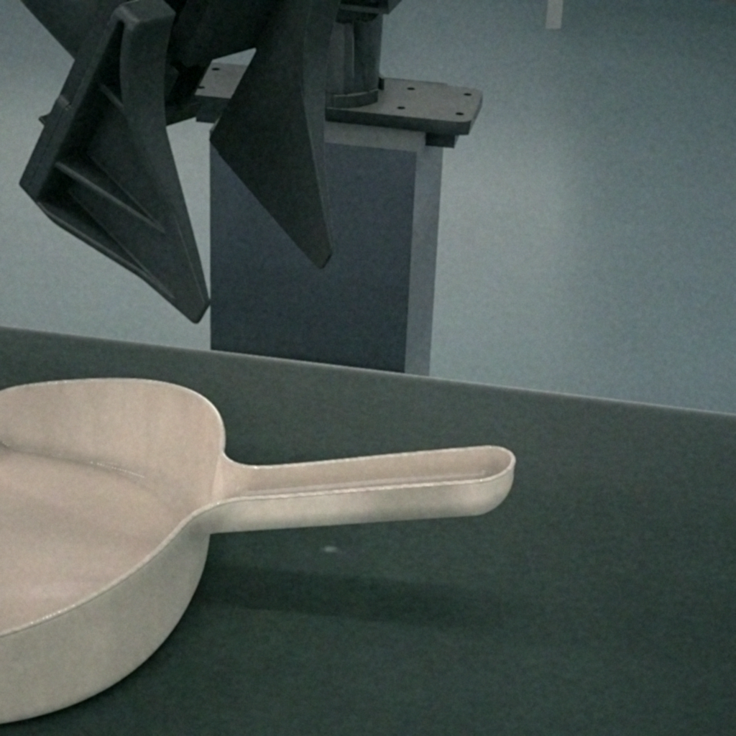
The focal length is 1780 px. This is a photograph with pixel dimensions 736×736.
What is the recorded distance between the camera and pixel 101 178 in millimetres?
675

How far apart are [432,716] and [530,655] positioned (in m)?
0.061

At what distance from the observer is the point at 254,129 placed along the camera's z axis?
0.739m

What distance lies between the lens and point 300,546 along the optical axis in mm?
832

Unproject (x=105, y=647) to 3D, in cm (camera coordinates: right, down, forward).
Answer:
(-10.5, 11.2, 71.2)

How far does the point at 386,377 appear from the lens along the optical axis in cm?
100.1

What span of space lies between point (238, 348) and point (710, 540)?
492mm

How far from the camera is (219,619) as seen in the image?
2.558 feet

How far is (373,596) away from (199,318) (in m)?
0.182

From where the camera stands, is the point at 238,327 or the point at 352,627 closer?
the point at 352,627

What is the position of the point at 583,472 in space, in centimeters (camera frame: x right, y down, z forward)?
(10.9, 5.3, 90.4)

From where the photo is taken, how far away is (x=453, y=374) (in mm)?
2664

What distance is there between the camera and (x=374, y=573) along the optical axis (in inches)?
32.10

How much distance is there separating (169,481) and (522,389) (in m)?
0.232

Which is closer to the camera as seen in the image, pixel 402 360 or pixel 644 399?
pixel 402 360

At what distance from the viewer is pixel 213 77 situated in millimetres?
1247

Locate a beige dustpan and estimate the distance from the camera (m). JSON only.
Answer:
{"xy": [113, 554], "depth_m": 0.818}

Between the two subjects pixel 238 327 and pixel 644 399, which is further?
pixel 644 399
